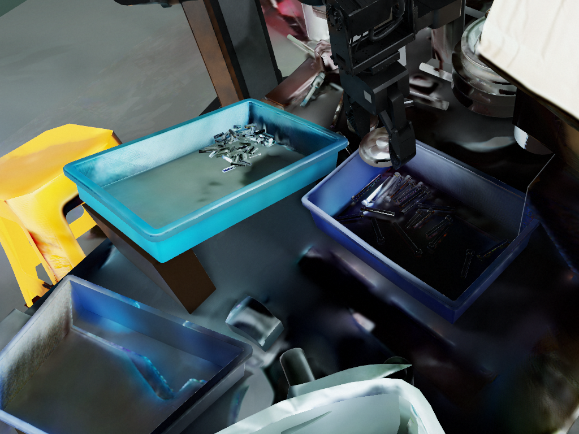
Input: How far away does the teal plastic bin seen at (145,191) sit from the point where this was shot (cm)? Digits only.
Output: 84.7
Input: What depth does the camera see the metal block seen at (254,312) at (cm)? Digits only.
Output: 77.0
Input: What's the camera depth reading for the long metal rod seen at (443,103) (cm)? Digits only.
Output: 96.5
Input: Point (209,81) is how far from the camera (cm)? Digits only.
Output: 218.2
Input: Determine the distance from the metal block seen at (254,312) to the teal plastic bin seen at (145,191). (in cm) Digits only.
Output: 26.0
